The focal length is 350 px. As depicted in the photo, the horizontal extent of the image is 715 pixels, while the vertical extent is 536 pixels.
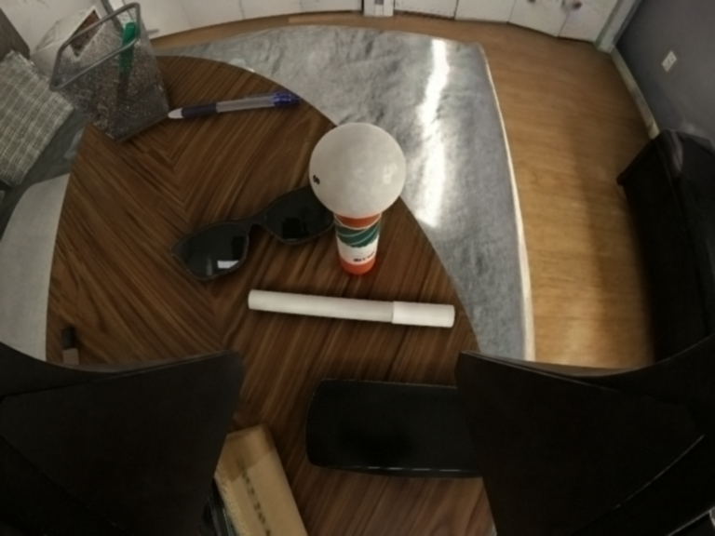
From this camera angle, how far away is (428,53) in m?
1.040

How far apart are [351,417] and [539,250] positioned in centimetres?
132.8

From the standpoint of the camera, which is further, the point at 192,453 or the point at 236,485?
the point at 236,485

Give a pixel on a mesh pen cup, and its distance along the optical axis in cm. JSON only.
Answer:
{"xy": [139, 126], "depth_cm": 31.0}

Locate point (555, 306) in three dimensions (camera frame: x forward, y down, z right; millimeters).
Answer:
(1228, 150, 769)

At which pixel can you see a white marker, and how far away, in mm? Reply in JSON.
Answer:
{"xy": [335, 307], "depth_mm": 243}

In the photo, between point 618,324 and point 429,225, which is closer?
point 429,225

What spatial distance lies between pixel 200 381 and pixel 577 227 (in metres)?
1.617

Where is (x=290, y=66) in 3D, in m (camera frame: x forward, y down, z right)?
(0.983, -0.636, -0.210)

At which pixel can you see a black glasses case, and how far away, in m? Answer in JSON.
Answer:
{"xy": [377, 447], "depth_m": 0.199}

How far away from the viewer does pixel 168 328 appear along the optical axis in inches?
9.90

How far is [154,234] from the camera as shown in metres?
0.275

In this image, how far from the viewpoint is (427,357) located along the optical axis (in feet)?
0.808

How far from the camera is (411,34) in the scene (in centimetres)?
109.5

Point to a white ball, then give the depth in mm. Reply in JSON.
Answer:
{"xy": [349, 180], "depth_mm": 133}

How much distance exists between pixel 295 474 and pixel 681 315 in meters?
1.511

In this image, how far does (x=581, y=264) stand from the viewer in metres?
1.282

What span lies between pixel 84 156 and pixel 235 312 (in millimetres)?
273

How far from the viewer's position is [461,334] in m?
0.251

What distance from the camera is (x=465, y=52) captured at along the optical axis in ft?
3.499

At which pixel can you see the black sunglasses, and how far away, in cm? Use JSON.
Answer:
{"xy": [298, 225], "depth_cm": 26.0}
